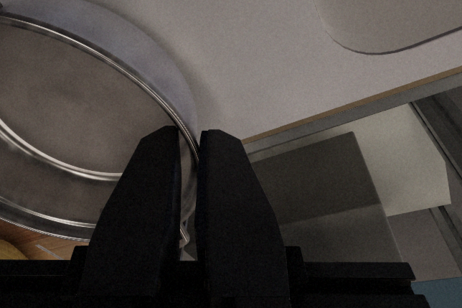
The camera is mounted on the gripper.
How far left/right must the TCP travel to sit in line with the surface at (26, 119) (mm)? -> left by 70
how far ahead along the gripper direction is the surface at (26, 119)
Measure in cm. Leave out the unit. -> 3.0
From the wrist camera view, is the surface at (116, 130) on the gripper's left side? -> yes
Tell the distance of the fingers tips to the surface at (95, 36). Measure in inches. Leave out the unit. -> 1.8
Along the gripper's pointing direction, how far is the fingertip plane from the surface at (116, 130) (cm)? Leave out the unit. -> 2.7
